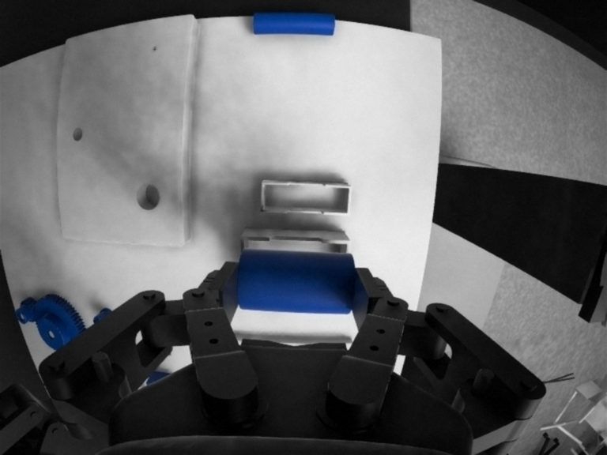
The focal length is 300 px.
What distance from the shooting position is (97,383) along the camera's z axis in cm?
6.2

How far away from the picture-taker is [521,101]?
39.81 inches

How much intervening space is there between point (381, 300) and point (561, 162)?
1602mm

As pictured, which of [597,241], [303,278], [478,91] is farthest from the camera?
[478,91]

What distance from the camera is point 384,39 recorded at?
171mm

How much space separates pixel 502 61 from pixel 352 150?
1311 millimetres

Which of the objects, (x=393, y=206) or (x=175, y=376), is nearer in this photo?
(x=175, y=376)

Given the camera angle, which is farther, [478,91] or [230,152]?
[478,91]

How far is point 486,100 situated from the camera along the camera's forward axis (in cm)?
101.0

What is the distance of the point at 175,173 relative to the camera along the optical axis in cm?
17.2

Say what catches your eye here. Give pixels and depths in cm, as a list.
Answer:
- thick blue cylinder [320,292]: 14.5 cm
- small blue gear [24,306]: 18.9 cm
- thin blue cylinder [268,24]: 15.4 cm

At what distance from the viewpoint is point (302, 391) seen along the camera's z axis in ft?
0.210

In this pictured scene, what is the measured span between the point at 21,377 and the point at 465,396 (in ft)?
1.512

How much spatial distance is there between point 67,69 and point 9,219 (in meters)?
0.150

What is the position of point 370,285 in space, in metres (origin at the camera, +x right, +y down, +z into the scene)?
(0.029, 0.025, 0.127)

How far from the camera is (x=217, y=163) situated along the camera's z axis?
0.186 m

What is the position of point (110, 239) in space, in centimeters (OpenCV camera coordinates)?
(-13.3, 0.8, 18.0)

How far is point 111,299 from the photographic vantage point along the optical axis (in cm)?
20.5
